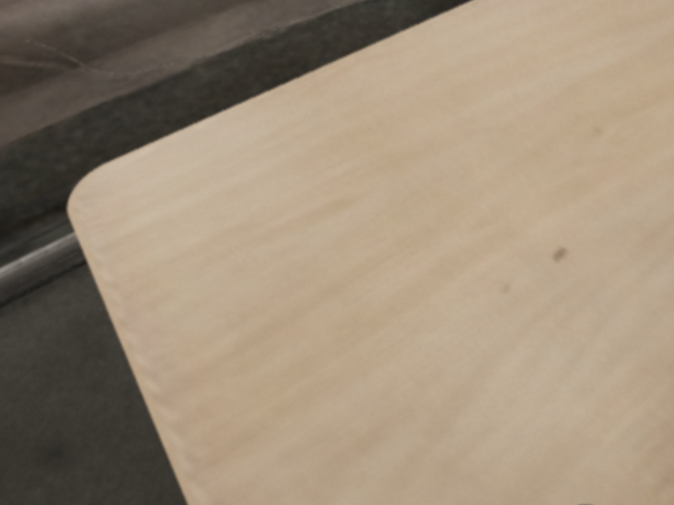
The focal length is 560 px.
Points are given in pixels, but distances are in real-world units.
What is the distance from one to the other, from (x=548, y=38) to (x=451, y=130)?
0.369 feet

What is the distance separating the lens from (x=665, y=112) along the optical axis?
30.1 cm

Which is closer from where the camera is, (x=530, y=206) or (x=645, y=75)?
(x=530, y=206)

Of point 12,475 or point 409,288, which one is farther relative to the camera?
point 12,475

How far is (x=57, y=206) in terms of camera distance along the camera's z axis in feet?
4.073

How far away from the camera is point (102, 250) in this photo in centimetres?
30.1

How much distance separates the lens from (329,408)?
0.231 metres

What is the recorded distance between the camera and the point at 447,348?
0.238 m

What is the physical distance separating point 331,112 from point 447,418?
0.654ft

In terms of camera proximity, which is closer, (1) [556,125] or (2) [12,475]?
(1) [556,125]

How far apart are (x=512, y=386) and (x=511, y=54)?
22.9 cm

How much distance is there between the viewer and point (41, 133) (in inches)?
55.09

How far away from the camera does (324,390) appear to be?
236mm

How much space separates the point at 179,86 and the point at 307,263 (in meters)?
1.296

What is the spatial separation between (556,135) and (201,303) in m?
0.210

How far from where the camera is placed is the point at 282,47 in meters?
1.488

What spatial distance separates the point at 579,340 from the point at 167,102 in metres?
1.346

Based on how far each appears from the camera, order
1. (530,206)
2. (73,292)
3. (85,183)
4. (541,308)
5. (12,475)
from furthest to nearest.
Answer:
(73,292) → (12,475) → (85,183) → (530,206) → (541,308)

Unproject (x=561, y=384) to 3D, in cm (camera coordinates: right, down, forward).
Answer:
(9.2, 5.4, 22.0)

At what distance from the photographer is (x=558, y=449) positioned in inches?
8.12

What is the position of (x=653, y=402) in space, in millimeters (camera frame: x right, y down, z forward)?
(125, 59, 210)

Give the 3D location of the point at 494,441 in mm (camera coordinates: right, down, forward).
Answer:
(61, 72, 212)

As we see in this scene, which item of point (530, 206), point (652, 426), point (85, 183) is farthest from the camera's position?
point (85, 183)
